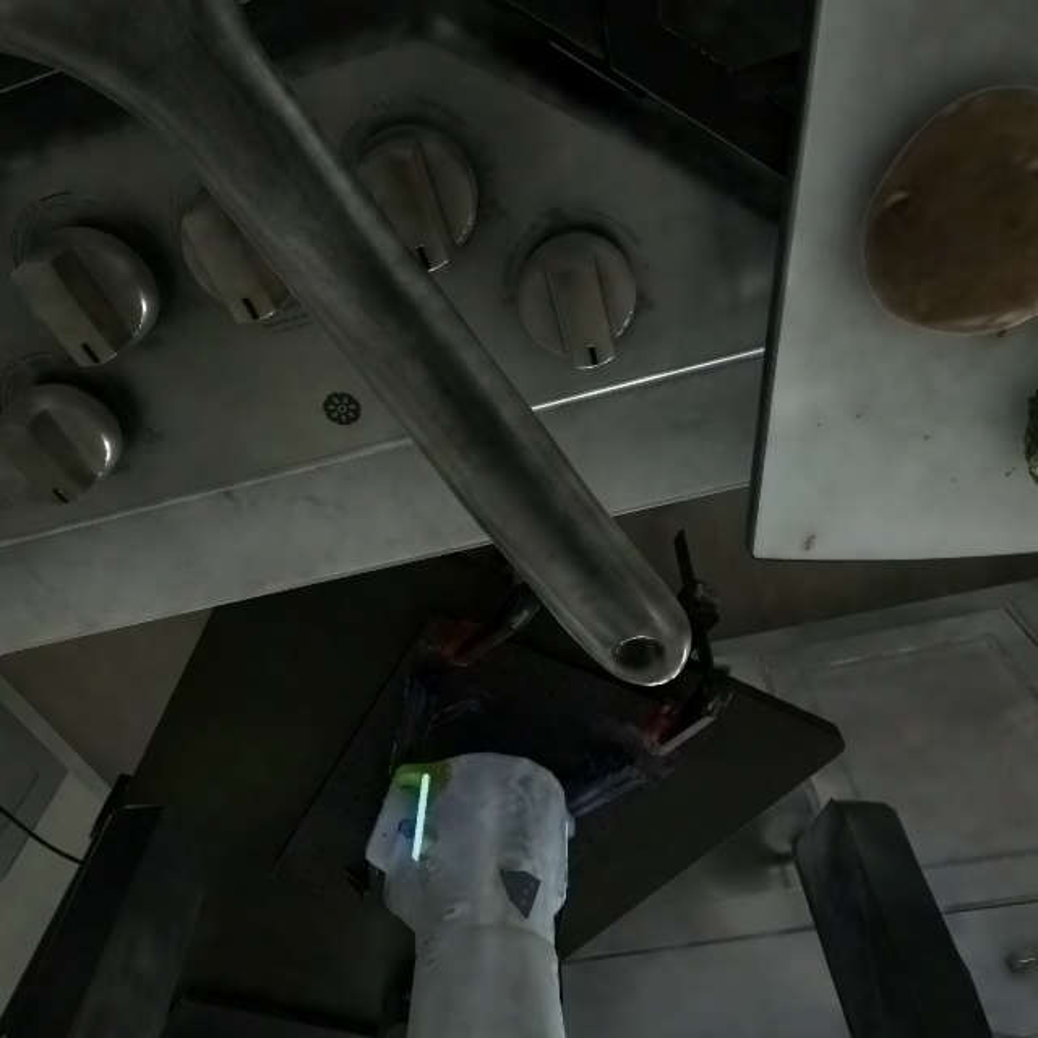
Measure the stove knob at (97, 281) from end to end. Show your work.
Physical size ~ 4.0 cm
Edge pixels: (47, 327), (133, 249)
Size in pixels = sqrt((133 - 47)**2 + (327 - 249)**2) = 116 px
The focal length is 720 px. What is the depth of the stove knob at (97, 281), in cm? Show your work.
Distance = focal length * physical size / size in pixels = 720 * 4.0 / 116 = 24.8 cm
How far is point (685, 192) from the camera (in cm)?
26.0
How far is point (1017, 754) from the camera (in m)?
1.200
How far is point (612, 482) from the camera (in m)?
0.343
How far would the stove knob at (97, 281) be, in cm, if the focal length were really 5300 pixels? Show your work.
Distance = focal length * physical size / size in pixels = 5300 * 4.0 / 116 = 182.8 cm
